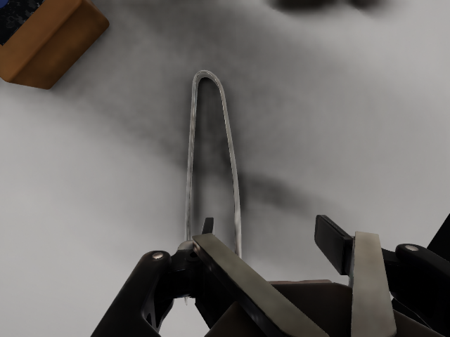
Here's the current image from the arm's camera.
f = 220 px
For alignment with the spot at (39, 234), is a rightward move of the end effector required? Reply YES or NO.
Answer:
NO
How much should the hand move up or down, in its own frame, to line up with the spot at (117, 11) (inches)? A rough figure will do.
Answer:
7 up
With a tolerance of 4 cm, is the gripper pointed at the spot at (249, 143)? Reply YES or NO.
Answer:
NO
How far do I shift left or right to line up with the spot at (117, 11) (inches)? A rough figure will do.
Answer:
5 to the left
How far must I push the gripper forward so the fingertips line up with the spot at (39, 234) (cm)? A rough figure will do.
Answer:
7
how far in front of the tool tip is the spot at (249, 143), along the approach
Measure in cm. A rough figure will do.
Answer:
6
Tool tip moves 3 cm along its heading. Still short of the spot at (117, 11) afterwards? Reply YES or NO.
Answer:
YES
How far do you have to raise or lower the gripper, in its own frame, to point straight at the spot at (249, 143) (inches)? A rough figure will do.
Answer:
2 up
